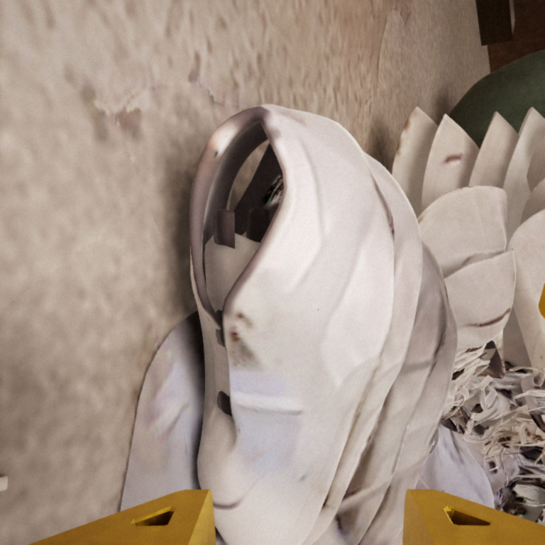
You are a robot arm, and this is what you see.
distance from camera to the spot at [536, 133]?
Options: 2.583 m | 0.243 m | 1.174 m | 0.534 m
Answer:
0.534 m
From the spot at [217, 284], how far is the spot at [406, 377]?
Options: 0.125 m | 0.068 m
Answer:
0.125 m
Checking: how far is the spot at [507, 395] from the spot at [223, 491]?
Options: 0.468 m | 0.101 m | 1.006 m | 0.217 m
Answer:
0.468 m
